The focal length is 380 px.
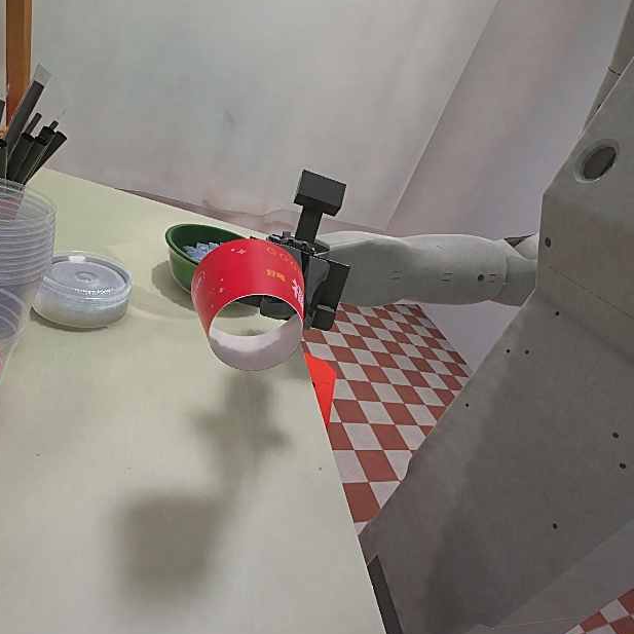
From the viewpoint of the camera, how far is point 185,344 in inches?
18.96

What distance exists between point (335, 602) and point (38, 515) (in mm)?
223

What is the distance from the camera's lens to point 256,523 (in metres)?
0.32

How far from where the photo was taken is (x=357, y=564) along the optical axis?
32.4 centimetres

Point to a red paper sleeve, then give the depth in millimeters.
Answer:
(266, 276), 238 millimeters

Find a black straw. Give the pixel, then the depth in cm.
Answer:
[24,170], 43.2 cm

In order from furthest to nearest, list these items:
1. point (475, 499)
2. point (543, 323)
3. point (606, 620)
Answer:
1. point (606, 620)
2. point (475, 499)
3. point (543, 323)

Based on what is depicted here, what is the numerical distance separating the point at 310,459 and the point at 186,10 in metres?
1.52

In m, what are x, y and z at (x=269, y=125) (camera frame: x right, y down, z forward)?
(-0.203, -0.821, 1.659)

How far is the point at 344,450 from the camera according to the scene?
1.49 metres

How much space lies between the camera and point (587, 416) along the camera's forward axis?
30.4 cm

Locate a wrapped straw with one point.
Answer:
(19, 124)

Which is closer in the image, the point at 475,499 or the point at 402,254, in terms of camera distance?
the point at 475,499

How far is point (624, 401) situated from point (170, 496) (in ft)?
1.18

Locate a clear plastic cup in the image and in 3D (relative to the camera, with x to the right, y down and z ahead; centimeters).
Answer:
(39, 216), at (-26.1, -9.5, 36.6)

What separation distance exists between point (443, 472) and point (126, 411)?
1.116 ft

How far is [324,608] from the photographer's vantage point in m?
0.28

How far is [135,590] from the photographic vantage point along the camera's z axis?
25.2 centimetres

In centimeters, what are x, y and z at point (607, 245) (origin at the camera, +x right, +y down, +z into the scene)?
(20.6, -5.1, 27.0)

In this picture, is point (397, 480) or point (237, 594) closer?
point (237, 594)

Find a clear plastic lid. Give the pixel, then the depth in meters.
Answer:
(68, 276), 0.441 meters

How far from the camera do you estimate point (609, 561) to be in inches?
12.21
